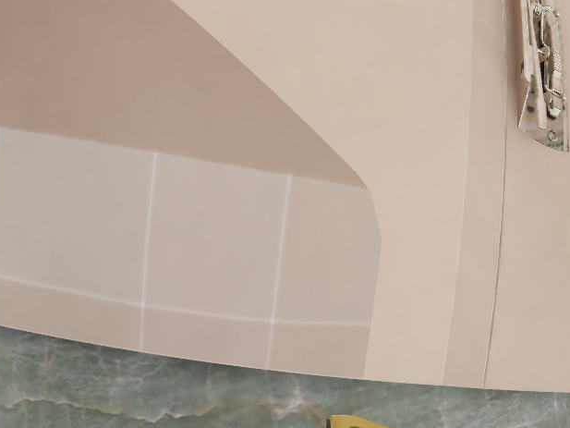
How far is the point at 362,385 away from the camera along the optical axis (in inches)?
6.30

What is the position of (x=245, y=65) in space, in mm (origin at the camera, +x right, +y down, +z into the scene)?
(-14, -51, 163)

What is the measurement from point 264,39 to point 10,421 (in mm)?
155

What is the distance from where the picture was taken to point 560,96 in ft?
0.634

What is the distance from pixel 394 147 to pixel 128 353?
114mm

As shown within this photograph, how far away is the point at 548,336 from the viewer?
17.6 cm

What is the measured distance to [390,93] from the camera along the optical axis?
6.90 inches

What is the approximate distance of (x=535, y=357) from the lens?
17.3 cm

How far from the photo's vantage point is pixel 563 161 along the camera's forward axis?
0.193 metres

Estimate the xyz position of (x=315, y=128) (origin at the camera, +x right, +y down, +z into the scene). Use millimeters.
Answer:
(10, -29, 166)

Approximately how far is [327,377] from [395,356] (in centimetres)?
2.5

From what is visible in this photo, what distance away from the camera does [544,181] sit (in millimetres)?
188

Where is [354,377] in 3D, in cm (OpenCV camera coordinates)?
(2.3, 5.4, 15.6)

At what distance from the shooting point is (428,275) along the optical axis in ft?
0.553

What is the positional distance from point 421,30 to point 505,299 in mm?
111

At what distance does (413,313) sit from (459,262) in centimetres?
2.7

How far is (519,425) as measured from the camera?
17.0cm
